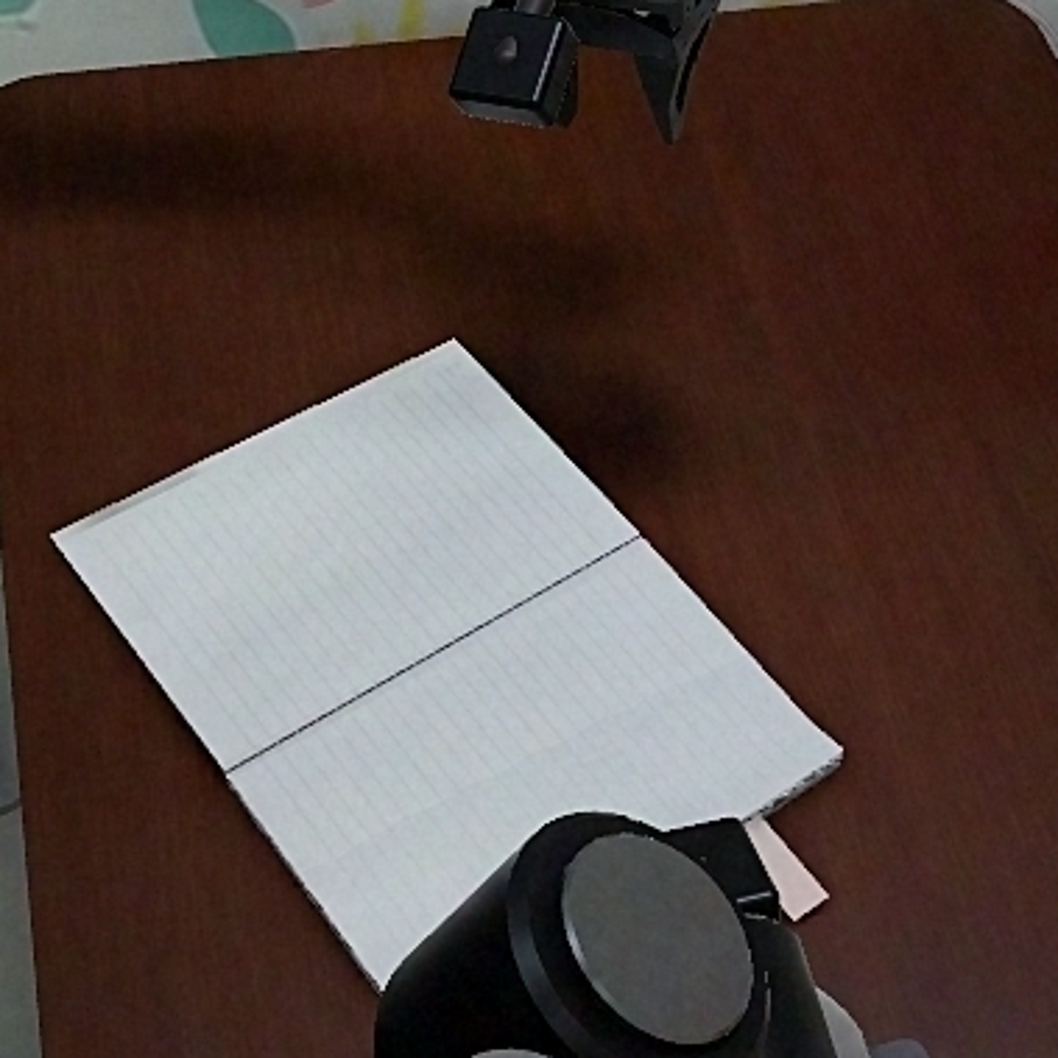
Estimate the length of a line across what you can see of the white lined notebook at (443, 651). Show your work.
Real size: about 21.2 cm
Edges: (238, 800), (627, 519)
Size in the image = sqrt((627 - 238)^2 + (800 - 519)^2) = 480 px
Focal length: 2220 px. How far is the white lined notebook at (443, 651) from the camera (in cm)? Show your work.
Depth = focal length * real size / size in the image = 2220 * 21.2 / 480 = 98.0 cm
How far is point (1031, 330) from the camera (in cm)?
114.8
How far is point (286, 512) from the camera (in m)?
0.996
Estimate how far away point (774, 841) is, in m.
0.916
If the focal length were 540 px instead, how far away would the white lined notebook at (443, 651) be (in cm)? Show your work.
Depth = focal length * real size / size in the image = 540 * 21.2 / 480 = 23.9 cm
